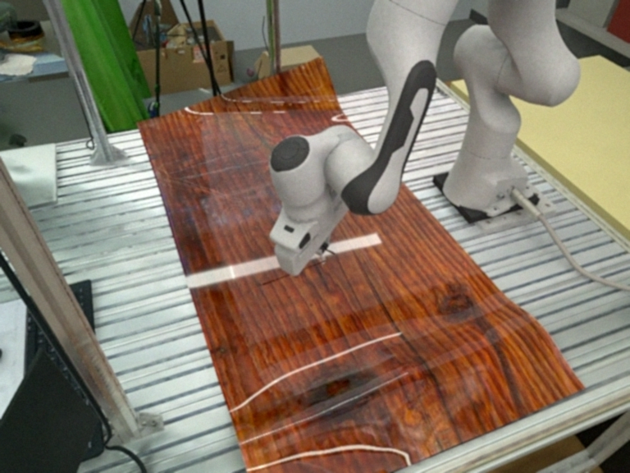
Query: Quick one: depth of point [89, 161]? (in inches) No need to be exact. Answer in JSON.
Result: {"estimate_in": 51}
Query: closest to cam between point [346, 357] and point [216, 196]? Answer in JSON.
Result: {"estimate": "point [346, 357]"}
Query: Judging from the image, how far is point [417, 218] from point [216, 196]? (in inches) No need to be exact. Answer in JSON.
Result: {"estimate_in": 20}
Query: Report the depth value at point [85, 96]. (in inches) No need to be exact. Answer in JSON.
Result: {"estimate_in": 46}
